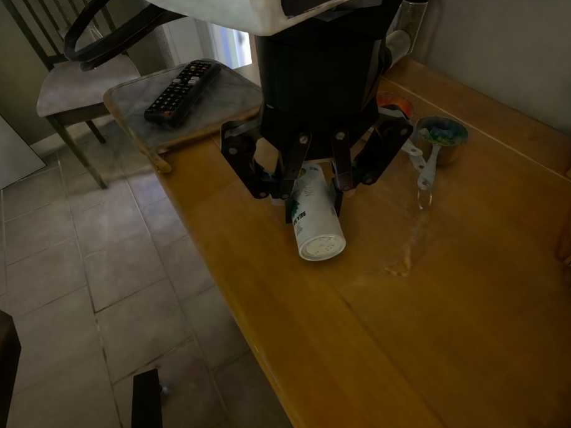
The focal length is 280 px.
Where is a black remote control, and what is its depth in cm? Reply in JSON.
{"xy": [201, 76], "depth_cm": 41.7}
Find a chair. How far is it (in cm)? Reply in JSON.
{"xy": [62, 92], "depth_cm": 124.1}
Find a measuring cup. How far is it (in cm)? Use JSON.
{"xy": [437, 157], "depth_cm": 33.1}
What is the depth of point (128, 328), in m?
1.12
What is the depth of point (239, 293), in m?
0.25
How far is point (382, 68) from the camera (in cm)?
15.7
